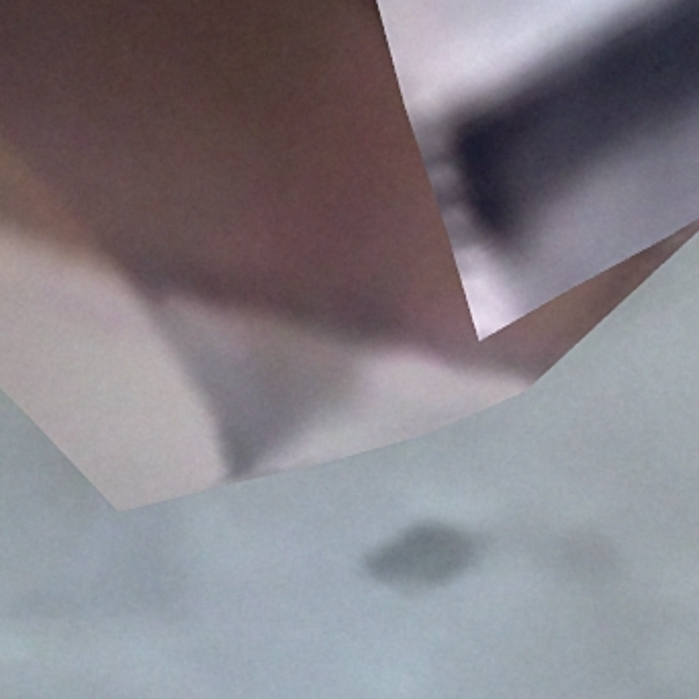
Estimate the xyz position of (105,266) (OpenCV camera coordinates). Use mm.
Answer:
(-27, -9, 142)

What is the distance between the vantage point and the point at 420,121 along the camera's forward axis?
98 mm

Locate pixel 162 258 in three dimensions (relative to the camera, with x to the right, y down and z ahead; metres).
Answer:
(-0.020, -0.010, 0.142)

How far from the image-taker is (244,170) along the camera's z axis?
0.438 feet

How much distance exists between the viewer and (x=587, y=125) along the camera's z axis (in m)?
0.10

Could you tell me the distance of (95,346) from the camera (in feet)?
0.50

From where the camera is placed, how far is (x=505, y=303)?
0.370ft

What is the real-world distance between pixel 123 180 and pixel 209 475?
5.0 centimetres

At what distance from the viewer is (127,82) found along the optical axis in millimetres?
125

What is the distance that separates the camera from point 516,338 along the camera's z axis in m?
0.15

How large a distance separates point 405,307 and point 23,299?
4.3 cm

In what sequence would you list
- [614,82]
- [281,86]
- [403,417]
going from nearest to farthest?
[614,82] < [281,86] < [403,417]

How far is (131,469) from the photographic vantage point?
0.553 feet

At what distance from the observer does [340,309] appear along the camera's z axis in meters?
0.15

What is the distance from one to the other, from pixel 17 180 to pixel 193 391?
37mm

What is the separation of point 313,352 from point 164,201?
28mm

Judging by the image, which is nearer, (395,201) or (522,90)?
(522,90)

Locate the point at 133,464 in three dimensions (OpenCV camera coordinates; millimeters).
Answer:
(-28, 15, 168)

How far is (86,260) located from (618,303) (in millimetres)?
60

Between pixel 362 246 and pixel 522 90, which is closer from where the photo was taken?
pixel 522 90

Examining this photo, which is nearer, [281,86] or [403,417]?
[281,86]

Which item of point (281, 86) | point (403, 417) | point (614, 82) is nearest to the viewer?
point (614, 82)

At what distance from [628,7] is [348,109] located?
0.138 feet
